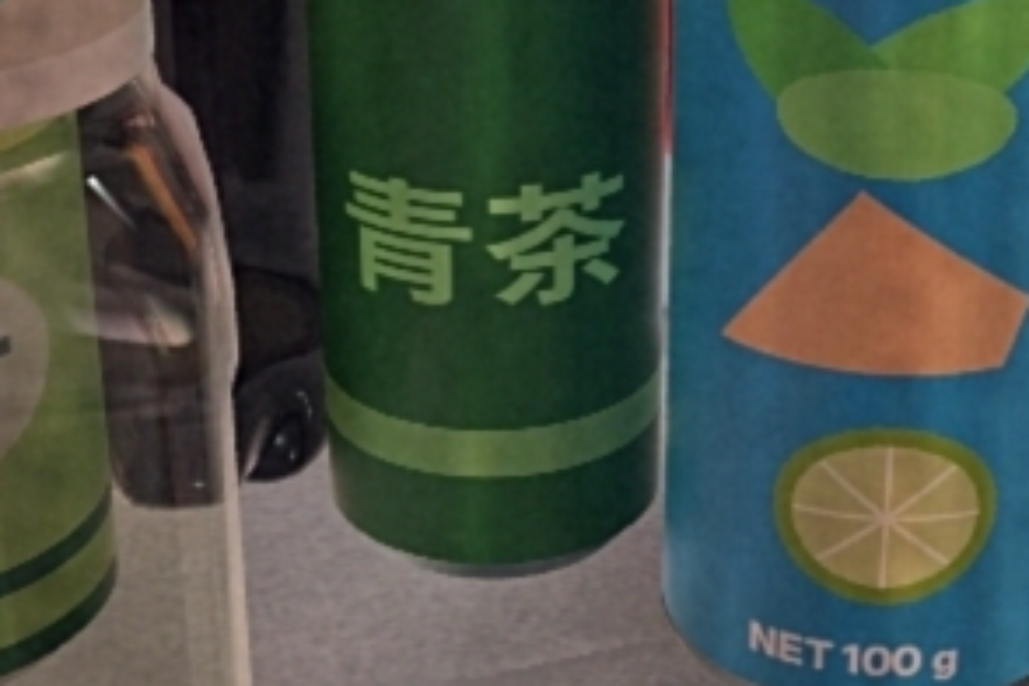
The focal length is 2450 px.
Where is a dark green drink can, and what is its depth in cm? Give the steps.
Pixel: (547, 152)
Edges: (315, 192), (664, 192)
Size in the image = 664 - 315 = 349 px
Real size: about 5.6 cm
Depth = focal length * real size / size in the image = 2450 * 5.6 / 349 = 39.3 cm
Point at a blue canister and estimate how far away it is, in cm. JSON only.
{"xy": [901, 75], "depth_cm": 33.1}
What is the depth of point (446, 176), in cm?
37.4
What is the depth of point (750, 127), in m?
0.34
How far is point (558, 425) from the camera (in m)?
0.40
